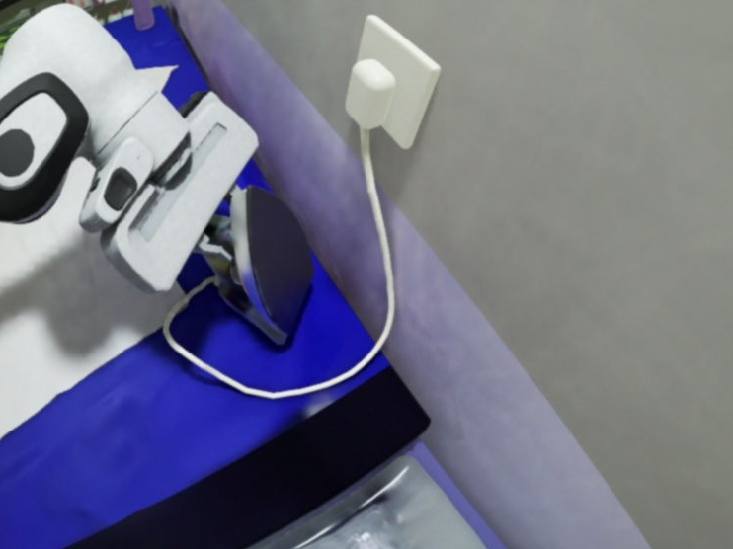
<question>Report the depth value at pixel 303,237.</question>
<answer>43.9 cm</answer>
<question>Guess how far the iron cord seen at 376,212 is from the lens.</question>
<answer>35.3 cm</answer>
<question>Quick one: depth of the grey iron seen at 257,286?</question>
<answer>35.7 cm</answer>
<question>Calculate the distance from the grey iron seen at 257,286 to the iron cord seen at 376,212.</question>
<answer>13.2 cm</answer>
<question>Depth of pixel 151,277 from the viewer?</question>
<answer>28.5 cm</answer>
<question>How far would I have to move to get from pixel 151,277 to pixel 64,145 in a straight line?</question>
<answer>12.7 cm</answer>
